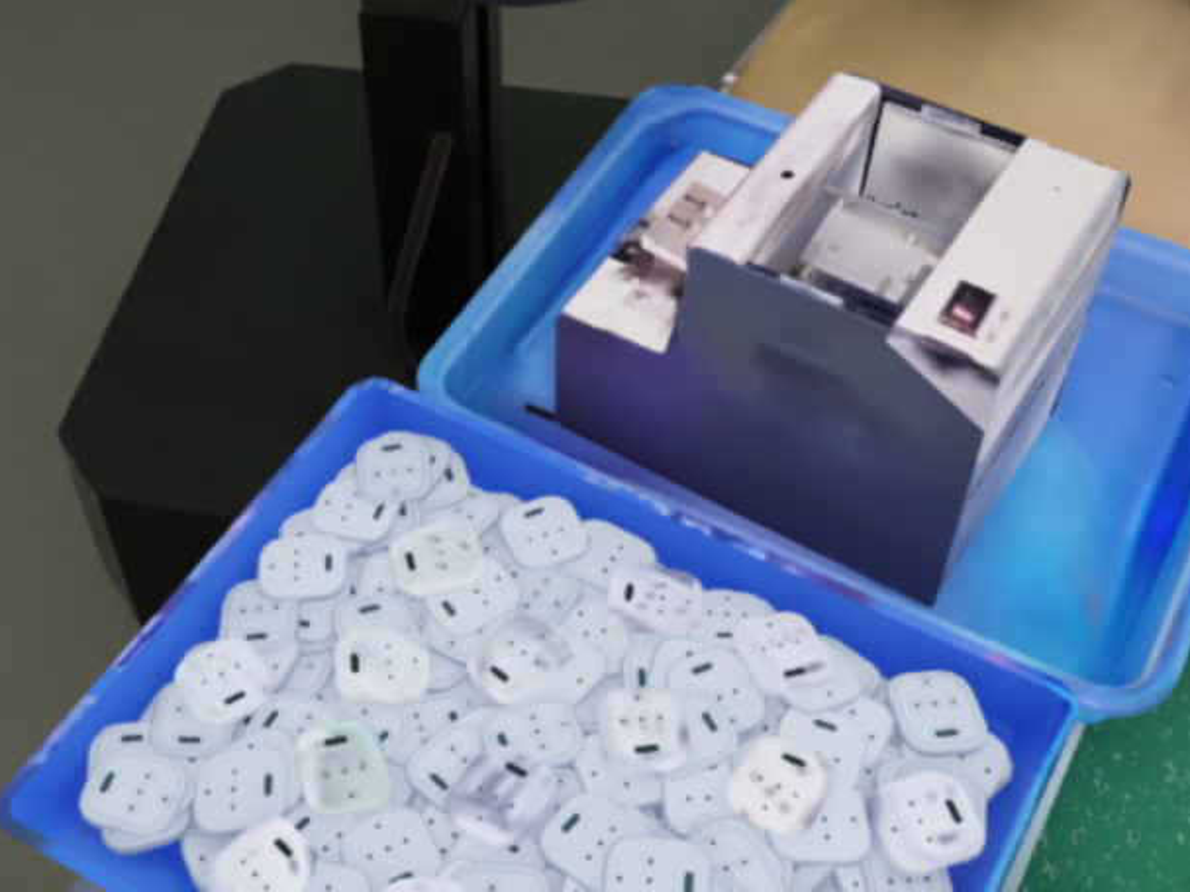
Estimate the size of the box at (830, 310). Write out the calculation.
Real span ≈ 18.5 cm
Edge pixels: (733, 512), (932, 102)
Apparent span = √((932 − 733)² + (512 − 102)²) = 456 px
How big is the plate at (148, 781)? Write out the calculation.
Real span ≈ 3.6 cm
Edge pixels: (88, 781), (179, 806)
Apparent span = √((179 − 88)² + (806 − 781)²) = 94 px
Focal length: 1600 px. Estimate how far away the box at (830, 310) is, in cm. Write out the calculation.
Depth = focal length × real span / apparent span = 1600 × 18.5 / 456 = 64.9 cm
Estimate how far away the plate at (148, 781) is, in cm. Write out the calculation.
Depth = focal length × real span / apparent span = 1600 × 3.6 / 94 = 61.3 cm
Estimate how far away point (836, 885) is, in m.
0.545
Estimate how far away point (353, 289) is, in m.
1.520
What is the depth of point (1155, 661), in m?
0.604
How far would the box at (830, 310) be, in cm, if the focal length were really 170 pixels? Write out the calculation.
Depth = focal length × real span / apparent span = 170 × 18.5 / 456 = 6.9 cm
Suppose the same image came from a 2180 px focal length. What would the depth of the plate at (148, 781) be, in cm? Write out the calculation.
Depth = focal length × real span / apparent span = 2180 × 3.6 / 94 = 83.5 cm
